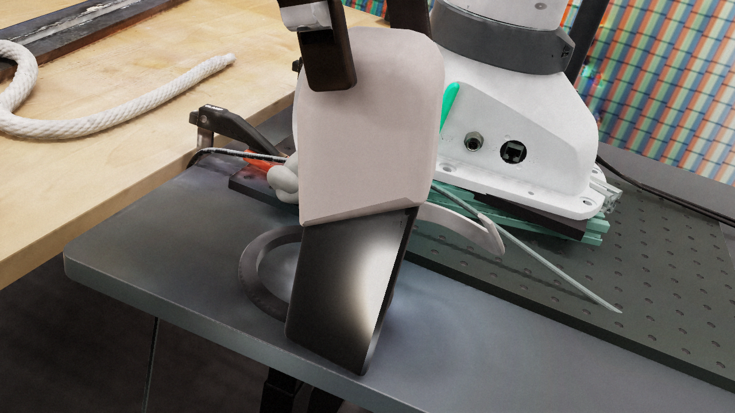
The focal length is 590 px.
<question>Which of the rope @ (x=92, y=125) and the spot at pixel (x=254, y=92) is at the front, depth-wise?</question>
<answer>The rope @ (x=92, y=125) sits closer.</answer>
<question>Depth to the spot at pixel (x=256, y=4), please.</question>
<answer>It's about 41.6 in away.</answer>
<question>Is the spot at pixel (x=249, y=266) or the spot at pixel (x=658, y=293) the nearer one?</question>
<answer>The spot at pixel (x=249, y=266), I think.</answer>
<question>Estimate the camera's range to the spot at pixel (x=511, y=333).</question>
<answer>Roughly 17.2 in from the viewpoint.</answer>
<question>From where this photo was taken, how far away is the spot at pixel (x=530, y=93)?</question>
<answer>Somewhere near 20.2 in.</answer>
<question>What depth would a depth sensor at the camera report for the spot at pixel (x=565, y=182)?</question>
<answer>Estimated at 21.0 in.</answer>
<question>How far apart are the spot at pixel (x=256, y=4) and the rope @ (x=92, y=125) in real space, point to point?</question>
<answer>I get 22.7 in.</answer>
